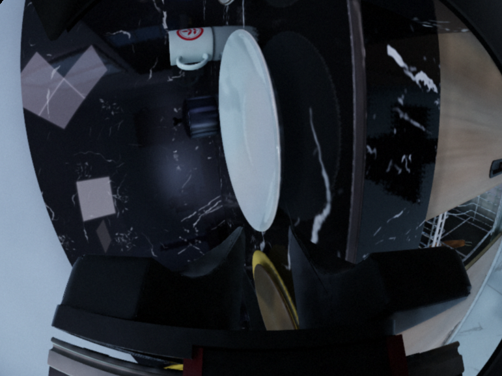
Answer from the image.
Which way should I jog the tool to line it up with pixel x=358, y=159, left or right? Right!
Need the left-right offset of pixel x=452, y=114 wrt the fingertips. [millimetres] Something like 202 mm right.
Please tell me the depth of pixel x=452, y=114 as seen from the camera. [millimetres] Estimated at 196 mm.
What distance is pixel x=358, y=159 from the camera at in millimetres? I'd say 135 mm.
